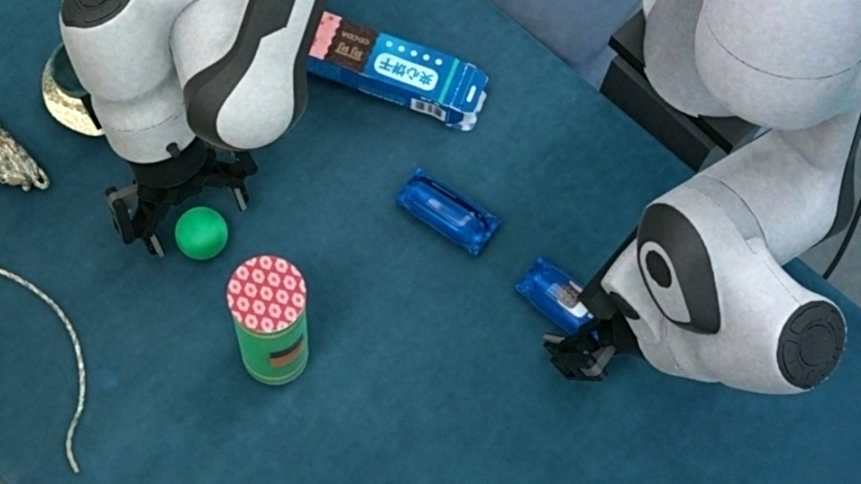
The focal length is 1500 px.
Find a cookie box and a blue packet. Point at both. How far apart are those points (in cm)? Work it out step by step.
Cookie box: pixel (359, 48), depth ≈ 153.5 cm
Blue packet: pixel (424, 187), depth ≈ 148.6 cm
Offset in the image plane ≈ 15.6 cm
Depth offset = 153.5 - 148.6 = 4.9 cm
Straight-line distance = √(offset in the image plane² + depth offset²) = √(15.6² + 4.9²) = 16.4 cm
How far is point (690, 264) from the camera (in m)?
1.145
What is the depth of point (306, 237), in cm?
151.5
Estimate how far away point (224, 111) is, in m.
1.190
